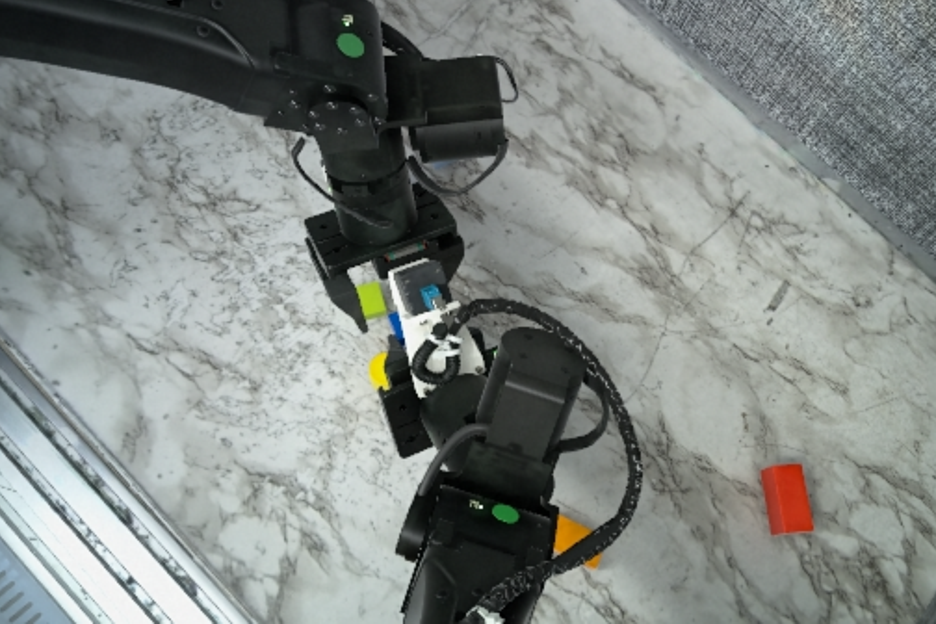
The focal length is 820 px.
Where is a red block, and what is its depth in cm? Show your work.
Location: (793, 506)
Opposite edges: (780, 464), (792, 534)
Apparent size = √((792 − 780)² + (534 − 464)²) = 71 px
Real size ≈ 6.2 cm
Distance from the camera = focal length × real size ÷ apparent size = 820 × 6.2 ÷ 71 = 71.6 cm
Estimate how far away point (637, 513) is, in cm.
74.0
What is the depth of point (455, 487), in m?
0.495
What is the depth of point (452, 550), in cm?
41.9
